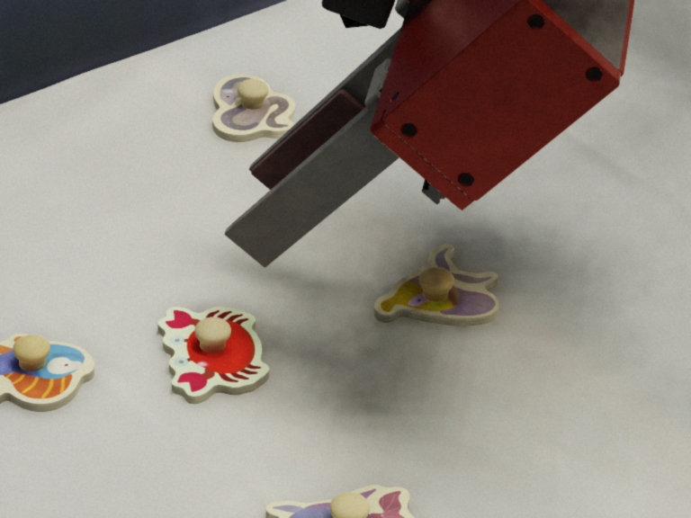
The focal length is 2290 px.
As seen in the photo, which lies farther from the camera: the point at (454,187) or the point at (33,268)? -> The point at (33,268).
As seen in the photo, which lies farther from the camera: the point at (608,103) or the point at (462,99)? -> The point at (608,103).
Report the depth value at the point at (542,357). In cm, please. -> 86.6 cm.
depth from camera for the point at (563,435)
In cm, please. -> 82.9 cm.
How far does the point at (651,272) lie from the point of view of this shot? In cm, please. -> 91.4 cm.
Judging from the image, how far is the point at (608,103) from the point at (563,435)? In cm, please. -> 23.4 cm.
